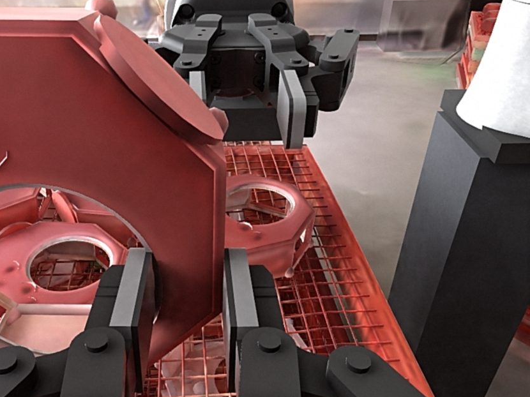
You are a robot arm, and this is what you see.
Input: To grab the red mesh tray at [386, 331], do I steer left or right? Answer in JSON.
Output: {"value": "right"}
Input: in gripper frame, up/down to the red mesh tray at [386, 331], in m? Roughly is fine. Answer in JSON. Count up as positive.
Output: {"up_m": -0.17}
